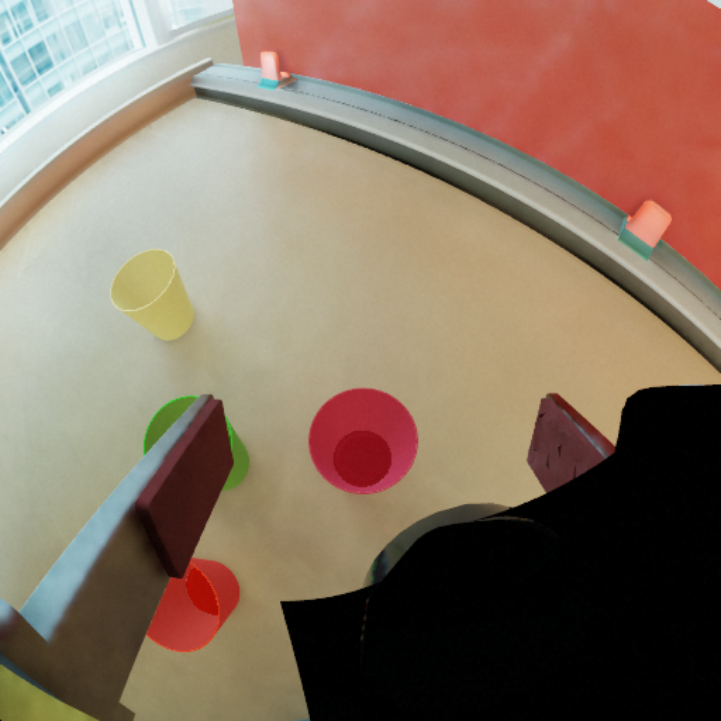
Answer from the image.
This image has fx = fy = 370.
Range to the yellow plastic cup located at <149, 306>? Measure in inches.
Looks like 11.9in.

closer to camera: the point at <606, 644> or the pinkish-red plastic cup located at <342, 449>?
Looks like the point at <606, 644>.

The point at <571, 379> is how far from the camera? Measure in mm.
About 357mm.

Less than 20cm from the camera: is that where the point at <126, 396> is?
No.

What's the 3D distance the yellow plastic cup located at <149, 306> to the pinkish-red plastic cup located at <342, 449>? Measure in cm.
roughly 22.3cm

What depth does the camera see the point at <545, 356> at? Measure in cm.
I'd say 36.8cm.

